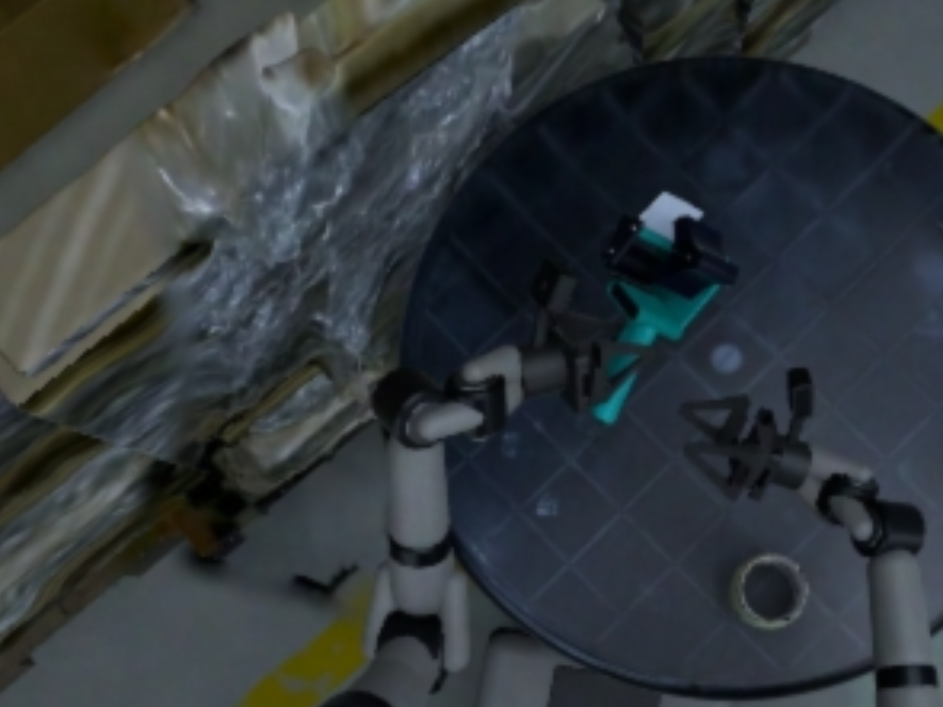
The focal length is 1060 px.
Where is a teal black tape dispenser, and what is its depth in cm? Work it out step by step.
Position in the image: (685, 276)
Opposite edges: (611, 298), (722, 238)
Size in the image = √((722 - 611)² + (298 - 238)²) = 126 px
True size ≈ 13.0 cm
Depth = focal length × true size / size in the image = 1060 × 13.0 / 126 = 109.4 cm
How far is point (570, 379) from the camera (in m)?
1.05
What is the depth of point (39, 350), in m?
1.26
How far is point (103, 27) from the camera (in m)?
1.25
